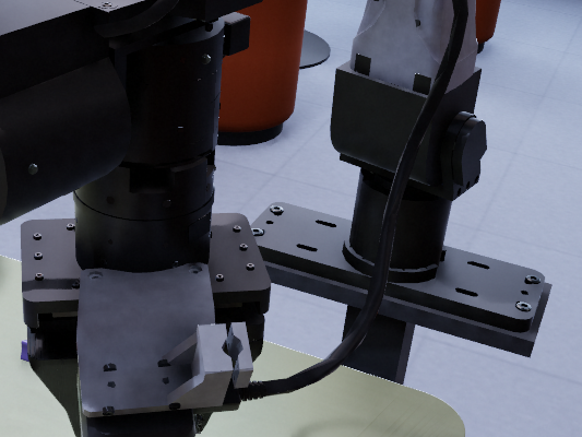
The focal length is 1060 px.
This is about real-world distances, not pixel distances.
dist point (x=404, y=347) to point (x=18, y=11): 17.8 inches
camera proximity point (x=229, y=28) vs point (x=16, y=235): point (x=229, y=28)
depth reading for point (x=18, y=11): 13.4 inches
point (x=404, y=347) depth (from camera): 28.8 inches
